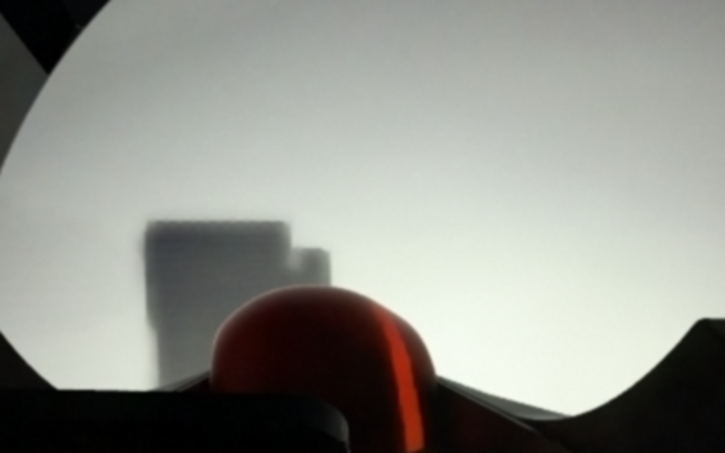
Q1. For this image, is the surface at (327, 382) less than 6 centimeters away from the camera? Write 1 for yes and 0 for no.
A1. 0

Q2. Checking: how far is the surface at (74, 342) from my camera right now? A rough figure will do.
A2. approx. 33 centimeters

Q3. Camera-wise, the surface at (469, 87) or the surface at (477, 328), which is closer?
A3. the surface at (477, 328)

